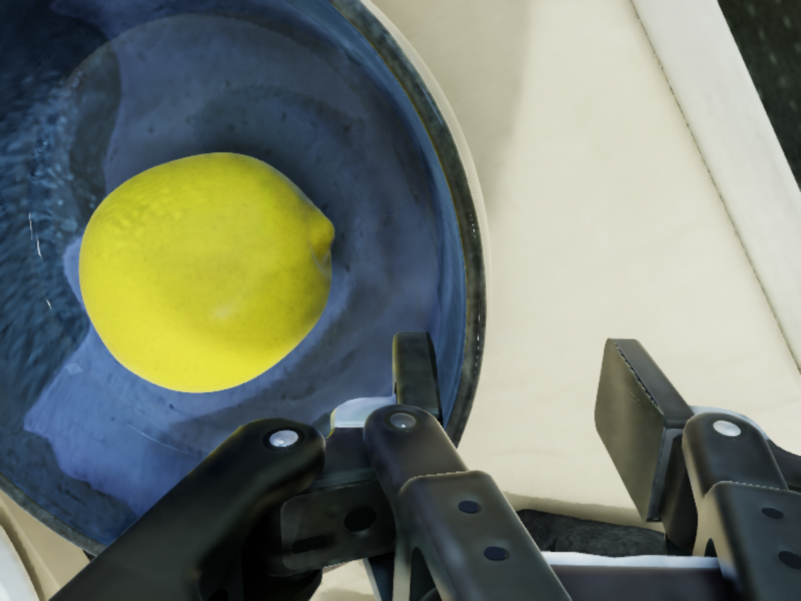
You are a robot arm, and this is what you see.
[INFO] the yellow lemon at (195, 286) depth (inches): 7.7
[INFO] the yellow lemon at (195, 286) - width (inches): 2.7
